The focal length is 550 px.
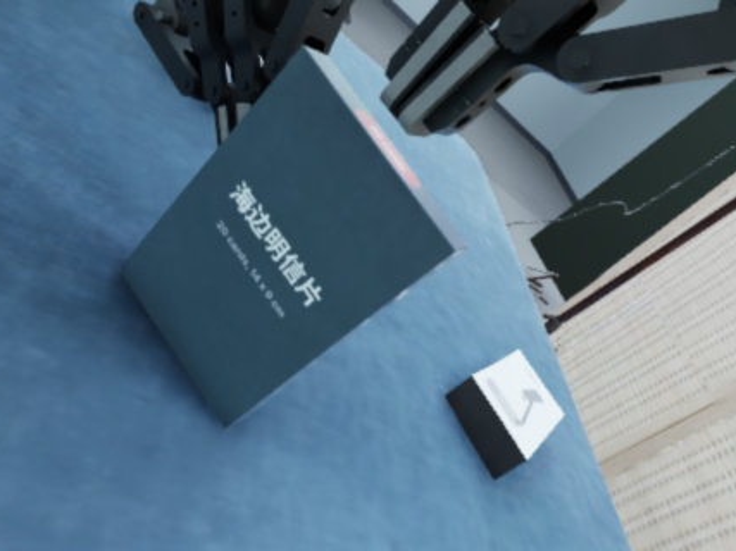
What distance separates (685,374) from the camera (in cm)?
109.7

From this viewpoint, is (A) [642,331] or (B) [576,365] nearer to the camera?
(A) [642,331]

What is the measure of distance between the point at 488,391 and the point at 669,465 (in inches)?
32.85

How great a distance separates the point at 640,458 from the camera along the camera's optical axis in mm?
1066

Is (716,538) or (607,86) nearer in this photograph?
(607,86)

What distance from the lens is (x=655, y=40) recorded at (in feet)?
0.43

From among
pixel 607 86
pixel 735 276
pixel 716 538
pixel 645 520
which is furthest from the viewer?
pixel 735 276

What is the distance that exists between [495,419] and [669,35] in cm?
29.8

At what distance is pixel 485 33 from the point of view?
5.99 inches

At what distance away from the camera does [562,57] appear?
0.14 meters

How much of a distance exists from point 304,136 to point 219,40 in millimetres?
92

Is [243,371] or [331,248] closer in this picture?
[331,248]

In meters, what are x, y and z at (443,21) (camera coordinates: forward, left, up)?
(0.157, -0.022, 0.073)

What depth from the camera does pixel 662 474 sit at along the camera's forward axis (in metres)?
1.01

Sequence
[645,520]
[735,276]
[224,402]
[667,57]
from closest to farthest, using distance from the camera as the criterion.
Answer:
[667,57], [224,402], [645,520], [735,276]

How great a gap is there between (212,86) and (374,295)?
0.448 feet

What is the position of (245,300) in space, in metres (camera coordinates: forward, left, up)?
(0.239, 0.053, -0.011)

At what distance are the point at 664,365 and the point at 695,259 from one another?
274mm

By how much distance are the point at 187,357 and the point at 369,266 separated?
111 mm

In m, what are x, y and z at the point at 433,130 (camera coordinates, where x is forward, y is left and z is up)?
(0.168, -0.020, 0.045)

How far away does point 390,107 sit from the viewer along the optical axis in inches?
6.73

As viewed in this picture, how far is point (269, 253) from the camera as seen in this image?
228mm

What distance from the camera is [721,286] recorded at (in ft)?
3.74
